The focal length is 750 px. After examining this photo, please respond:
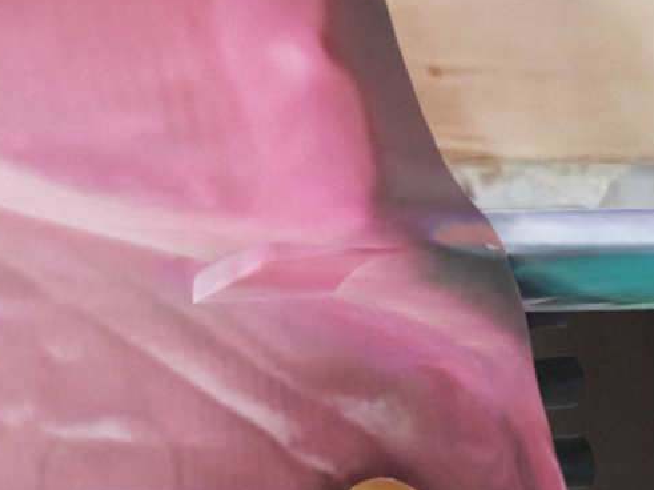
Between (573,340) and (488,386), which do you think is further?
(573,340)

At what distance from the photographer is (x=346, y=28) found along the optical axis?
14.2cm

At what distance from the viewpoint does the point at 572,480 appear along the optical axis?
38.8 cm

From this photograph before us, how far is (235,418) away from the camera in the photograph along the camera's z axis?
0.693 ft

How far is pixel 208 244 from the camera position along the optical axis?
0.171 meters

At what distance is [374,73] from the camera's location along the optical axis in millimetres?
141

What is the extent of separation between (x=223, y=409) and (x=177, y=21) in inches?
4.56

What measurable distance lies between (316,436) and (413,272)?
0.072 m

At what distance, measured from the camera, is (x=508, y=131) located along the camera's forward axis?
24.5 centimetres

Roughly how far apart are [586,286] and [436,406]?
0.052m

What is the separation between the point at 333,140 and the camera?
0.136 meters

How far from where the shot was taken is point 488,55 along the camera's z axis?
0.248 metres

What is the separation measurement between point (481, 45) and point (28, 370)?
0.554 feet

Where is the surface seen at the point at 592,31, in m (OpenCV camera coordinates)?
(0.081, -0.065, 0.256)

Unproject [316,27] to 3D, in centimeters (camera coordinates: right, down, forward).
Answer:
(-0.3, -3.8, 14.1)

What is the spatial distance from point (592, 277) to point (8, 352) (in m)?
0.158

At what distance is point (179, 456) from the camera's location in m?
0.207

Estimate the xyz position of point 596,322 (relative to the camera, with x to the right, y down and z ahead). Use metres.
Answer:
(0.130, 0.040, 0.384)

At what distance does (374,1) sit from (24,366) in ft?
0.448
